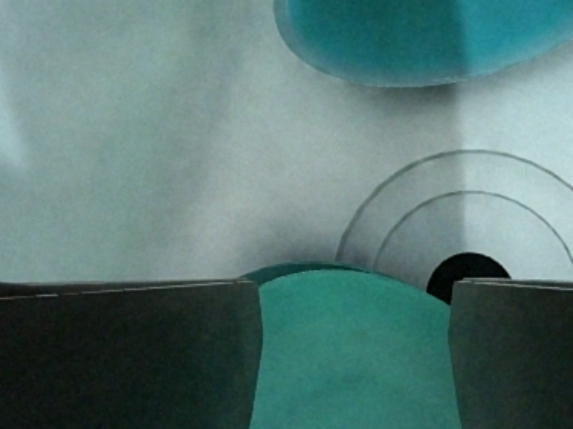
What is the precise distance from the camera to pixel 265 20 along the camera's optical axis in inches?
6.24

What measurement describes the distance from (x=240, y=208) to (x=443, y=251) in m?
0.05

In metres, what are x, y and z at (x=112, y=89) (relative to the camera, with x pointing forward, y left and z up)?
(0.146, 0.036, 0.026)

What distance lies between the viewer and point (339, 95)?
0.15 metres

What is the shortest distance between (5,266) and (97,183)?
0.080 feet

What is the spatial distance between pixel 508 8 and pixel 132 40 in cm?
7.7

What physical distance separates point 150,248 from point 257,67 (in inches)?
2.00

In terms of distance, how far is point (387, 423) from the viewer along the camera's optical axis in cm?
13.4

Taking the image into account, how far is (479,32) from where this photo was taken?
0.12m

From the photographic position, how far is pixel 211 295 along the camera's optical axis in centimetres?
6.9

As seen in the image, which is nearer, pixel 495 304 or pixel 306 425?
pixel 495 304

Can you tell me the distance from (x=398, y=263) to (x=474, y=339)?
0.07m

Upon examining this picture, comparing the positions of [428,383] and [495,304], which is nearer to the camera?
[495,304]

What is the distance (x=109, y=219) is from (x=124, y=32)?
42 millimetres

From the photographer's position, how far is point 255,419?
0.15 m

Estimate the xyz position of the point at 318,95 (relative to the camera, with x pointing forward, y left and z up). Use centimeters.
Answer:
(15.1, -0.7, 2.7)

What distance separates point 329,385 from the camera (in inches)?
5.60

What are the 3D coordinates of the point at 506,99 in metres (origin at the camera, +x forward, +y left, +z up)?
(0.130, -0.043, 0.023)

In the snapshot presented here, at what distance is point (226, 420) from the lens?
0.08 metres

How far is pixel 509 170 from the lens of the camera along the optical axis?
13.2cm
